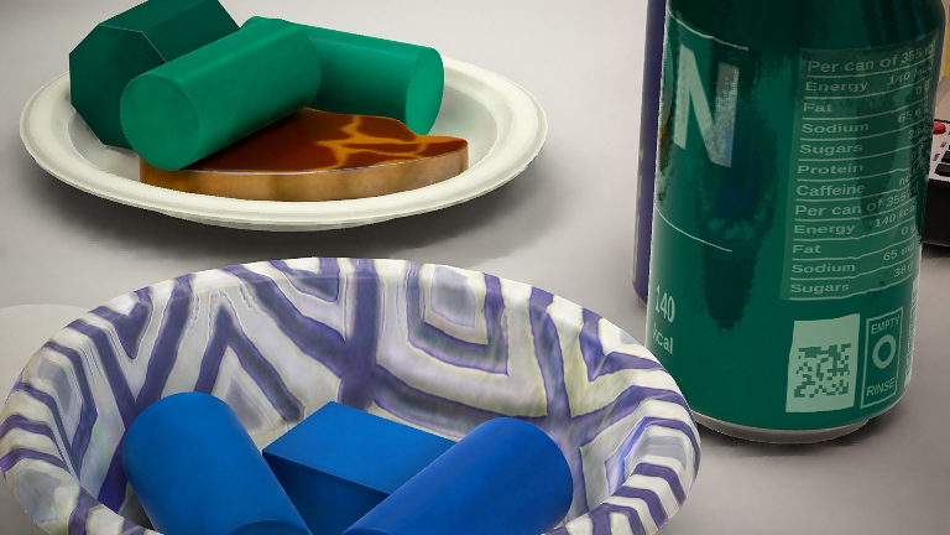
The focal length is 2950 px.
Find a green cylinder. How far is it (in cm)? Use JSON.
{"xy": [266, 71], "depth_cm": 84.0}
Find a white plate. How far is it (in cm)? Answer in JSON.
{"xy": [78, 155], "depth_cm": 83.2}
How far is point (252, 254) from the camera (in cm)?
81.0
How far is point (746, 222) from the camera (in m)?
0.685
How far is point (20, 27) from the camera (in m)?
0.973
